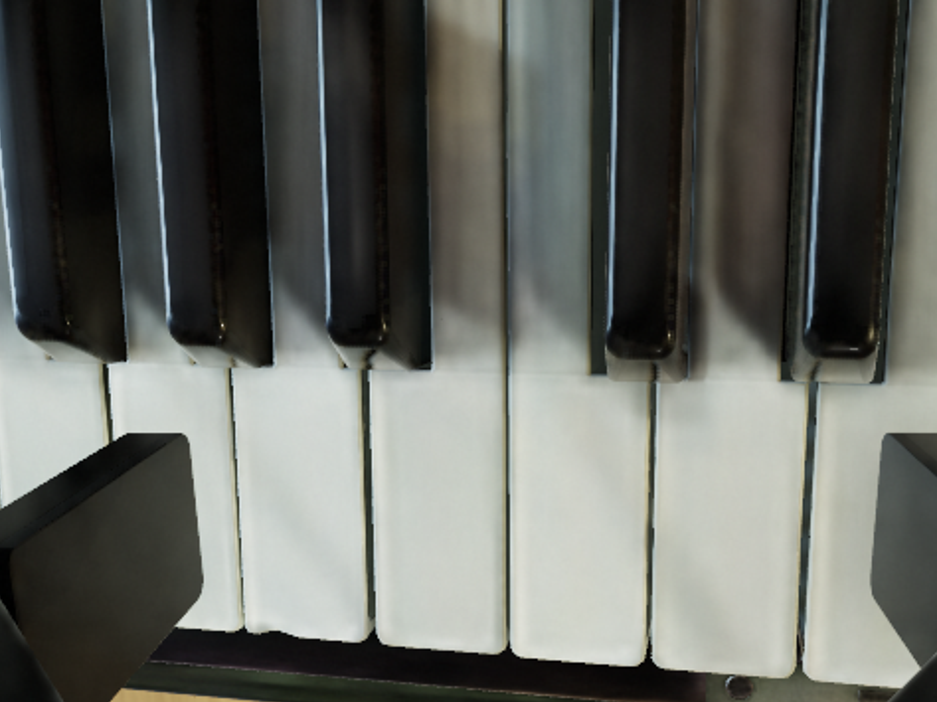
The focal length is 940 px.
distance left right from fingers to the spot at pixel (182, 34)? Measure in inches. 2.1 left
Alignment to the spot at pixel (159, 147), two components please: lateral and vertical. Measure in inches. 2.3 left / 1.8 up
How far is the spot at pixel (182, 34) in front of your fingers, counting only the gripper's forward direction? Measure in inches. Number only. 0.8
